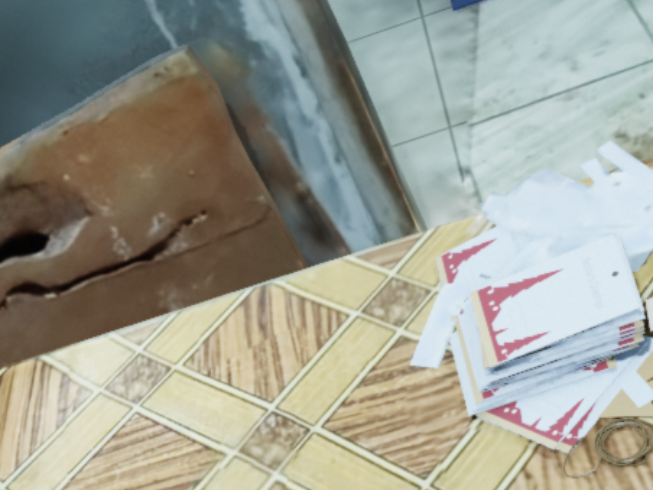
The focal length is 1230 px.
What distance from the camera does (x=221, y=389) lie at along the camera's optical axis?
2.648 feet

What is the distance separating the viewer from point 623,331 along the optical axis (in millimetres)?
694

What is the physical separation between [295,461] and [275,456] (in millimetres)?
16

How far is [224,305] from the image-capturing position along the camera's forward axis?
866mm

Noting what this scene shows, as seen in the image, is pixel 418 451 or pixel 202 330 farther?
pixel 202 330

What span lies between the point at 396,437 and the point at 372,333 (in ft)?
0.297

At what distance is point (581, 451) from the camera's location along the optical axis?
0.671 m

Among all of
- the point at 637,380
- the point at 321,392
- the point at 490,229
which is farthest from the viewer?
the point at 490,229

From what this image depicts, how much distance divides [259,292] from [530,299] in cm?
21.7

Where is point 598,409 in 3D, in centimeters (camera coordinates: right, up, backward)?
(15.3, -9.3, -68.5)

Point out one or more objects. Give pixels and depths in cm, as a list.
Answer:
- brown tag [634,399]: 68.0 cm
- white printed card [528,417]: 69.7 cm

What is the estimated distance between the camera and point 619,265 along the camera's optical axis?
721 mm

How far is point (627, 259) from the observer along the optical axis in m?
0.728

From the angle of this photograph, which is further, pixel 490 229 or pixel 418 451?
pixel 490 229

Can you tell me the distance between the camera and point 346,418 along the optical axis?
2.462ft

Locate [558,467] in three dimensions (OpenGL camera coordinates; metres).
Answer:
(0.127, -0.122, -0.669)

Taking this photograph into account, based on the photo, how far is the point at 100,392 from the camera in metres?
0.847

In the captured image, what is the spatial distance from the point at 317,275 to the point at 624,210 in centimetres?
21.7
